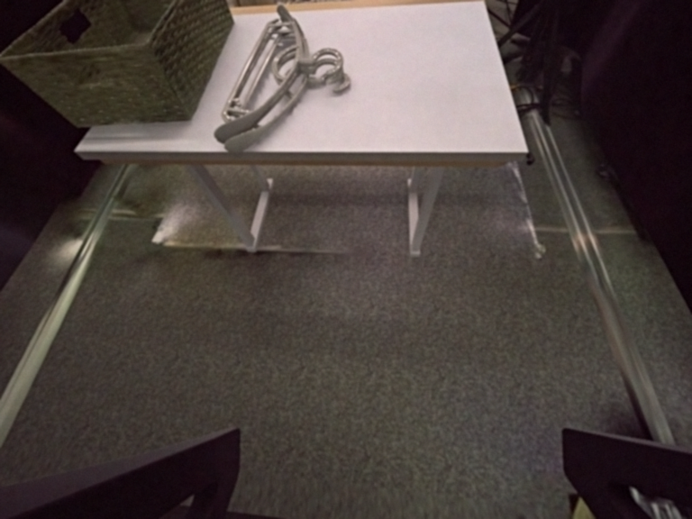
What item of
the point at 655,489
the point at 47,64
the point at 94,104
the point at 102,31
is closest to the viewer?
the point at 655,489

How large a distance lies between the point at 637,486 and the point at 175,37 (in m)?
0.69

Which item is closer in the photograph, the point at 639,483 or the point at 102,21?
the point at 639,483

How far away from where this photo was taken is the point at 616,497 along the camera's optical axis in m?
0.07

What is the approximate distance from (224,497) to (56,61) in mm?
669

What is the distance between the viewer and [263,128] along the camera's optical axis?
0.46 meters

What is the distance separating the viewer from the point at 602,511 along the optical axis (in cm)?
7.1

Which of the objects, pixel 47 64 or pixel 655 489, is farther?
pixel 47 64

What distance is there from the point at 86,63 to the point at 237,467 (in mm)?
629

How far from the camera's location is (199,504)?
2.67 inches

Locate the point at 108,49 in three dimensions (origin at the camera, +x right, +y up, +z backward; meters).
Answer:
(-0.357, 0.316, -0.409)

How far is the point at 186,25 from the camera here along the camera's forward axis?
0.50m

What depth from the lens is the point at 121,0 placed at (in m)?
0.65

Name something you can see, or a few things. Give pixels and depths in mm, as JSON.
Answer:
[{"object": "green woven basket", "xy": [160, 54], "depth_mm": 435}]

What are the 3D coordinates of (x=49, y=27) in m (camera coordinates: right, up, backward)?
(-0.543, 0.425, -0.499)

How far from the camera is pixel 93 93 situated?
47.5 cm

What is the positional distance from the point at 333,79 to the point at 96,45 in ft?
1.75

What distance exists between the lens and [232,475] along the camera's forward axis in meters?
0.08
